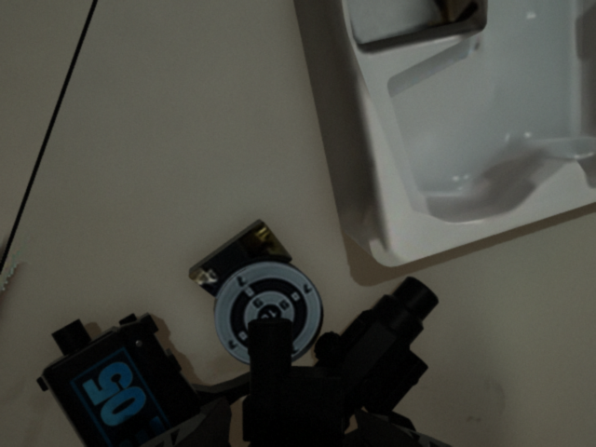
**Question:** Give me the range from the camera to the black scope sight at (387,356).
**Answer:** 15.5 centimetres.

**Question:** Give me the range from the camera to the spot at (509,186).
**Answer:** 15.8 centimetres.

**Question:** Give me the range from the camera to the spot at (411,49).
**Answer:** 13.6 centimetres.

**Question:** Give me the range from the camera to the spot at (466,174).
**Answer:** 16.6 centimetres.

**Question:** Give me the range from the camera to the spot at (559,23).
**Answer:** 16.4 centimetres.

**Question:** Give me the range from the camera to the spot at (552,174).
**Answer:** 14.9 centimetres.

